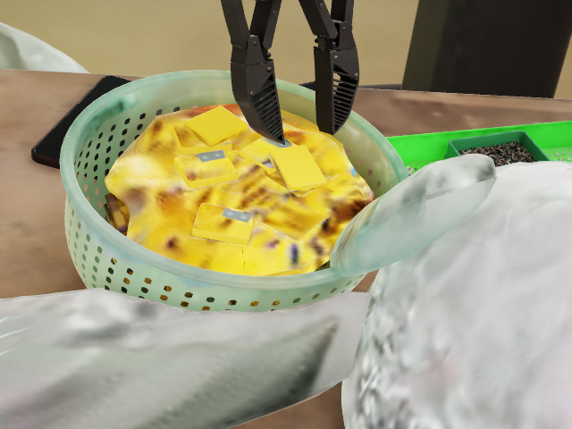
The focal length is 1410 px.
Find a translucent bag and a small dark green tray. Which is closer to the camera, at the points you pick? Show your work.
Translucent bag: pixel (361, 243), depth: about 90.5 cm
Small dark green tray: pixel (467, 142), depth: about 123.2 cm
Compare the depths: 90.5 < 123.2
Answer: translucent bag
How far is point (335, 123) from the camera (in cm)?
103.2
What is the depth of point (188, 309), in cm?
95.4
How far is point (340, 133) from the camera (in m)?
1.113
